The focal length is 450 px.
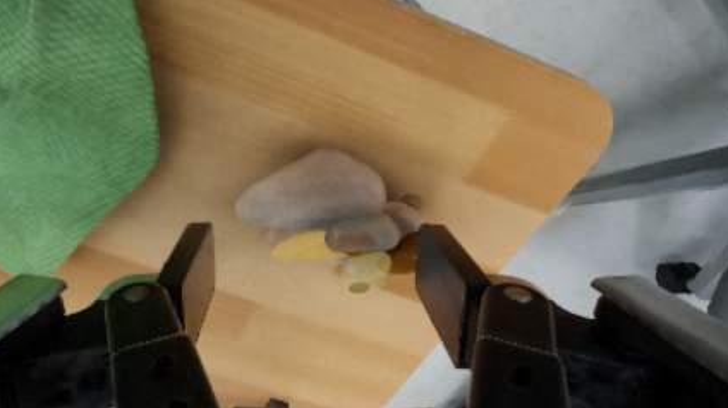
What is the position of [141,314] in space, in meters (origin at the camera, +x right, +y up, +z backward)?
(-0.041, -0.020, -0.078)

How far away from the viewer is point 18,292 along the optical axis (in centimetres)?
7.3

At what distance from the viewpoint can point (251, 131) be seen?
0.15 m

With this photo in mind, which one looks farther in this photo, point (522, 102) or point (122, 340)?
point (522, 102)

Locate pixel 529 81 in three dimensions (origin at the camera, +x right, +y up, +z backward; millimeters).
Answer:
(51, 39, -148)

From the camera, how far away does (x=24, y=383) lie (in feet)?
0.24

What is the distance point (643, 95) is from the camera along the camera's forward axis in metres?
0.78

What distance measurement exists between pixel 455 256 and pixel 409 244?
36 millimetres

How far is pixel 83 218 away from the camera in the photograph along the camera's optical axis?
14.5cm

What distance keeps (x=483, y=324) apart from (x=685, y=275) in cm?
104.3

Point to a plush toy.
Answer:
(354,216)

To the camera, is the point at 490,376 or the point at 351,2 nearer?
the point at 490,376

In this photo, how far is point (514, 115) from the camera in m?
0.15

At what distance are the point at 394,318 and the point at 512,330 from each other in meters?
0.13

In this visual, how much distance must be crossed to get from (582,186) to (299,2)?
2.350ft

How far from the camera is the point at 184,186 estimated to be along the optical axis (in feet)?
0.54

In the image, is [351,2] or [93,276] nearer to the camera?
[351,2]

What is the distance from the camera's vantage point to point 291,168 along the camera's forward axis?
14.2 cm
